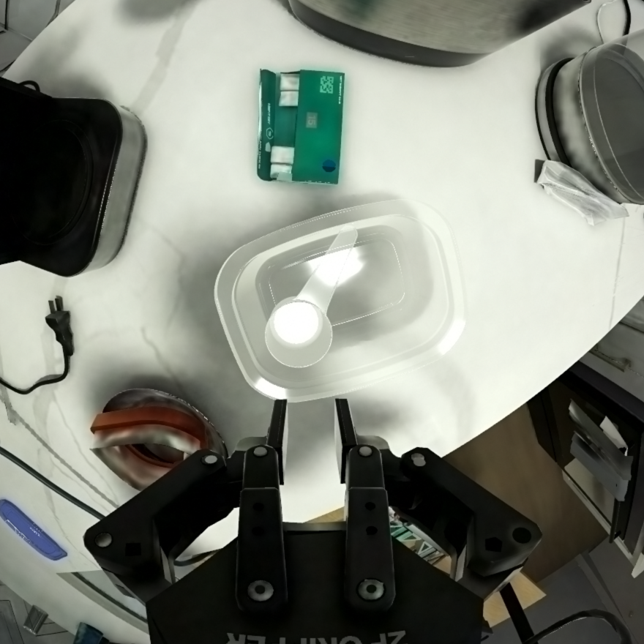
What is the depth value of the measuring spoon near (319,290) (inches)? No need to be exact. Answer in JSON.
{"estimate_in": 9}
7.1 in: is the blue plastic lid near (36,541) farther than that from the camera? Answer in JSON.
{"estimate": true}
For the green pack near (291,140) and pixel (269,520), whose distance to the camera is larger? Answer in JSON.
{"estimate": "green pack near (291,140)"}
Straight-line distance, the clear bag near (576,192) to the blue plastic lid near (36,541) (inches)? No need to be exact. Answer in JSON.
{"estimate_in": 38}
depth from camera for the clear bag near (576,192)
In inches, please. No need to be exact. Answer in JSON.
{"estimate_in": 9}
